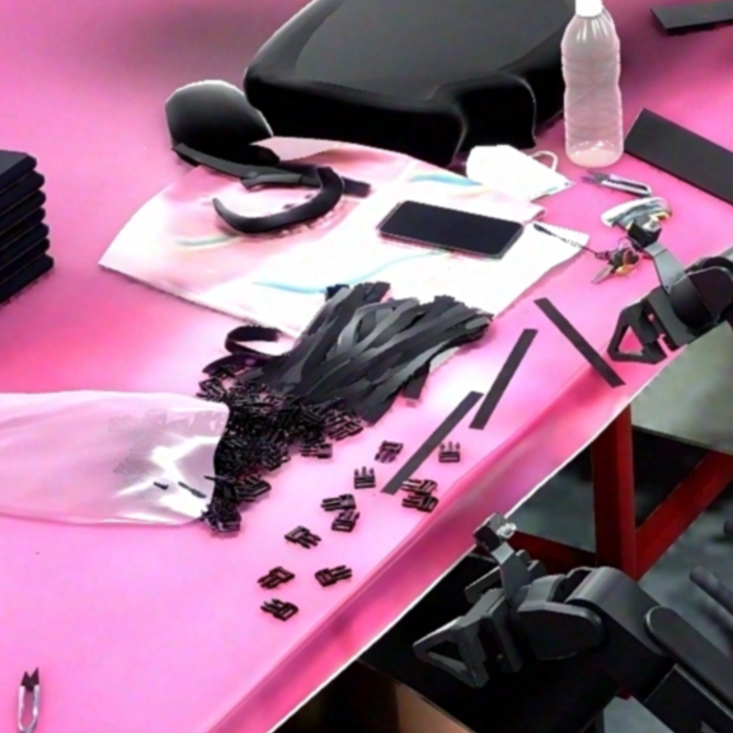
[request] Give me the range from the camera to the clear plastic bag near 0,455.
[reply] 3.38 m
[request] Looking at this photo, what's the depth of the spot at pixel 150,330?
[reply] 3.64 m
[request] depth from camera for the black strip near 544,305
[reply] 3.62 m
